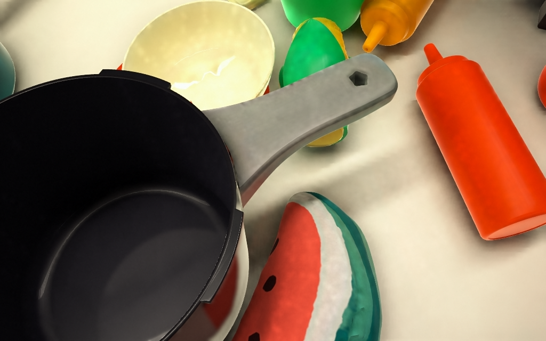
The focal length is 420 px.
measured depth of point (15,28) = 28 centimeters.
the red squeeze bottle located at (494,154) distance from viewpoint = 19 centimeters.
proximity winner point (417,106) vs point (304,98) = Point (304,98).
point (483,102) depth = 20 centimeters.
